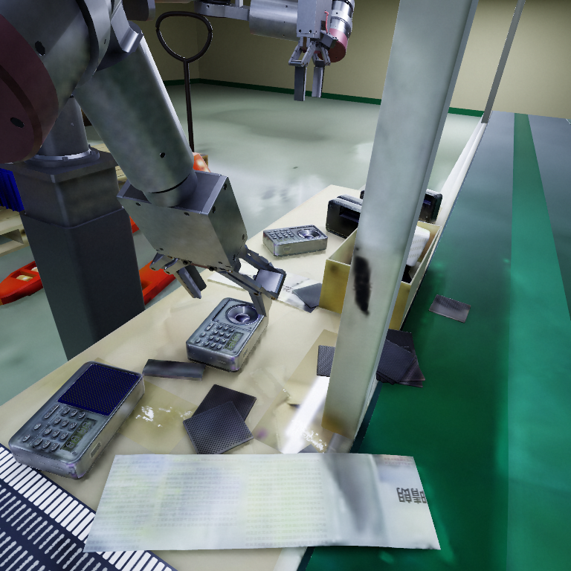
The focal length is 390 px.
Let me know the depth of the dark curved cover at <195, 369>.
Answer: 45.7 centimetres
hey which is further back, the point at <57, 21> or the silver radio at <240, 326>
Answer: the silver radio at <240, 326>
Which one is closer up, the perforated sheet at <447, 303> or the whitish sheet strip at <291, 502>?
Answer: the whitish sheet strip
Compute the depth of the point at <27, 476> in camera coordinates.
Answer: 34.1 centimetres
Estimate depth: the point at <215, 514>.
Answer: 32.1 centimetres
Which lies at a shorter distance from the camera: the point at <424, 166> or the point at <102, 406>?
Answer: the point at <424, 166>
